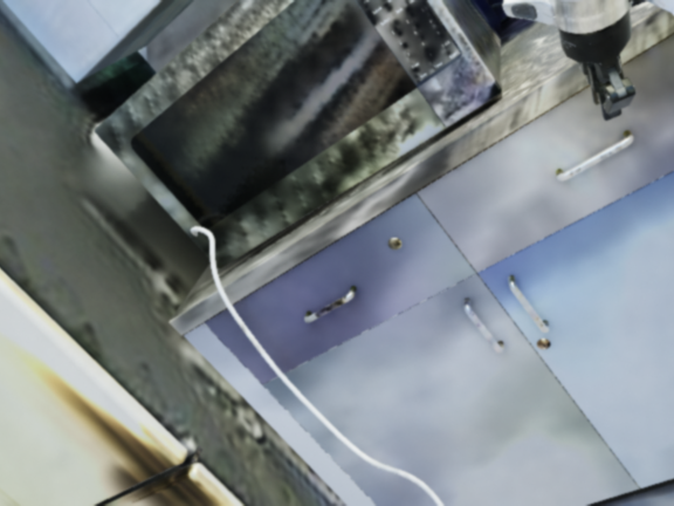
Query: I need to know: is the spot at (442,43) over 30 inches from the camera?
Result: Yes
Query: What's the depth to the drawer at (485,209)? Tell me briefly.
Result: The camera is 40.0 inches from the drawer at (485,209).
Query: is the spot at (206,2) behind the spot at (596,40) depth-wise
Result: Yes
Query: Verify: the spot at (224,257) has smaller depth from the camera than the spot at (364,1).
Result: No
